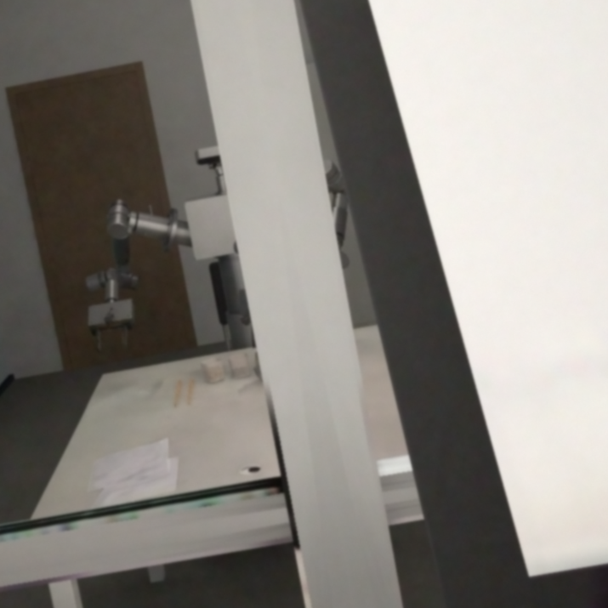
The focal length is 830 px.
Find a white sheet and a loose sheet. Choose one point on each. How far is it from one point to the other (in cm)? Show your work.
White sheet: at (140, 487), depth ≈ 191.5 cm
Loose sheet: at (100, 468), depth ≈ 207.5 cm
Difference across the image ≈ 11.4 cm
Depth difference = 207.5 − 191.5 = 16.0 cm
Total distance = √(difference across the image² + depth difference²) = √(11.4² + 16.0²) = 19.6 cm
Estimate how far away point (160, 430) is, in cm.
227.1
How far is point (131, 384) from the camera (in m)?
2.760
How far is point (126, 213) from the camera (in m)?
3.000
